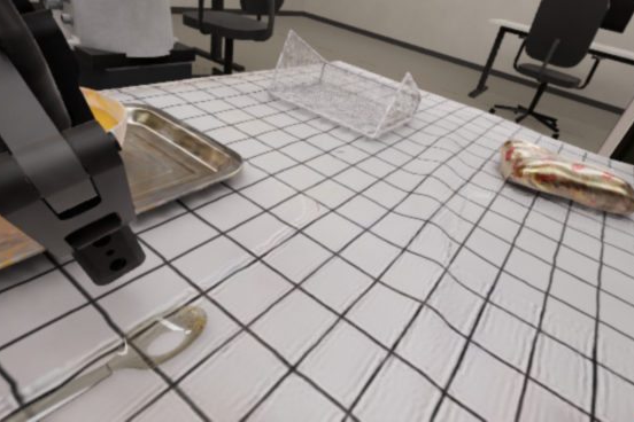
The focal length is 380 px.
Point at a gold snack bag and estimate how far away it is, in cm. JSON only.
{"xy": [584, 182], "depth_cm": 43.9}
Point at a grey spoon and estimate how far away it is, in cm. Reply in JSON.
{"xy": [192, 327], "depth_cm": 21.4}
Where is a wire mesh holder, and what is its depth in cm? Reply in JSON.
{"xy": [315, 90], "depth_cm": 63.3}
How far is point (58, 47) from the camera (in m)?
0.10
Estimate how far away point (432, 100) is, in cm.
74.6
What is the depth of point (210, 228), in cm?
29.2
